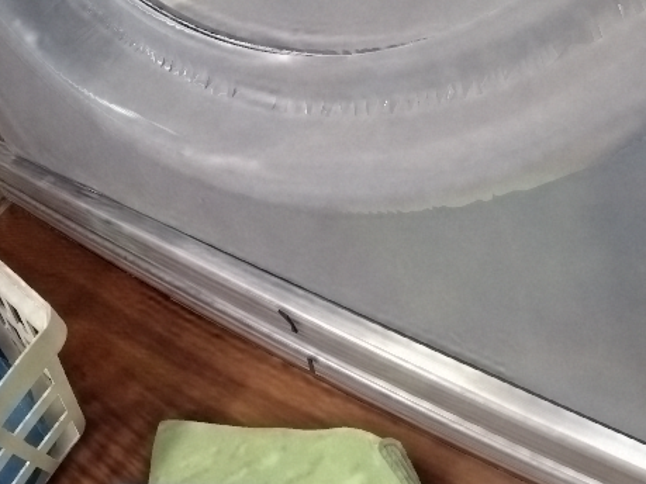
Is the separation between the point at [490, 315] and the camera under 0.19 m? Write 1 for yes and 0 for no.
1
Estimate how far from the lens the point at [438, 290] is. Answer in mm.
133 mm
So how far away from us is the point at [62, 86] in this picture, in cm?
18.3 cm
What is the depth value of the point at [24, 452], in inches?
6.7 in
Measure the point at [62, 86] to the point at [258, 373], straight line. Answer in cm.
12.6 cm
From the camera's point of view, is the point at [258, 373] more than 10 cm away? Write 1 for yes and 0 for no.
1
